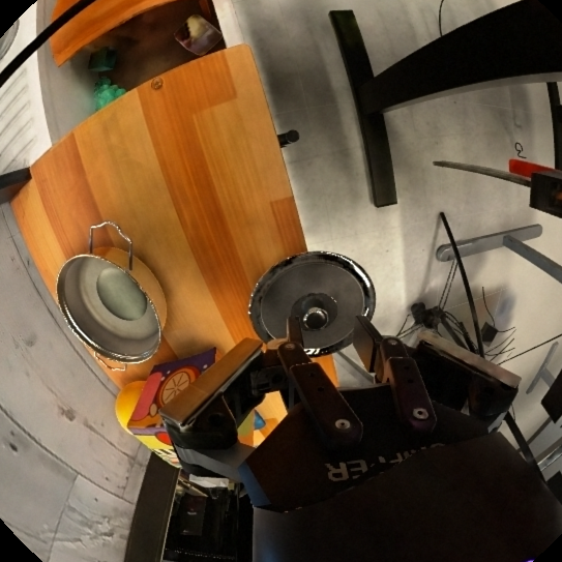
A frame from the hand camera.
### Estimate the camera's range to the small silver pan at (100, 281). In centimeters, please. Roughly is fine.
About 18 centimeters.

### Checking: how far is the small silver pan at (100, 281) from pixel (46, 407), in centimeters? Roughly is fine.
It's about 13 centimeters.

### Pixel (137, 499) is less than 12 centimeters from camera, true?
no

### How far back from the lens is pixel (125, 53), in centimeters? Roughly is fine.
It's roughly 16 centimeters from the lens.

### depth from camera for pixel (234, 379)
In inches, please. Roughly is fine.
About 4 inches from the camera.

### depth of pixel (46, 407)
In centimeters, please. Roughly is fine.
I'd estimate 14 centimeters.

